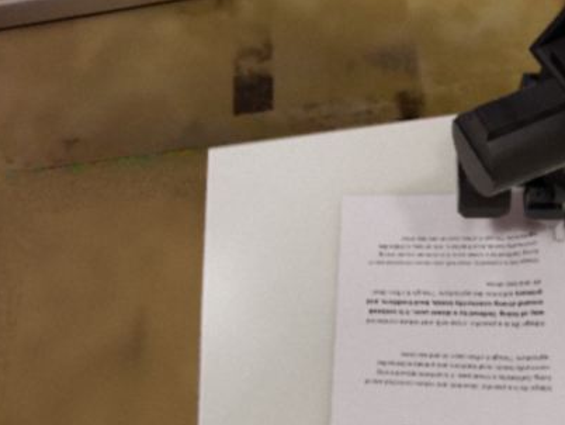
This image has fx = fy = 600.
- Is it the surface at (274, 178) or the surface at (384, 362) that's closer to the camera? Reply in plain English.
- In the comparison between the surface at (274, 178) and the surface at (384, 362), the closer to the camera is the surface at (384, 362).
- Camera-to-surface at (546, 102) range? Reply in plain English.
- Looking through the camera, the surface at (546, 102) is about 35.3 centimetres away.
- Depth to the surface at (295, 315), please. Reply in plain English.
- The depth of the surface at (295, 315) is 57.7 centimetres.
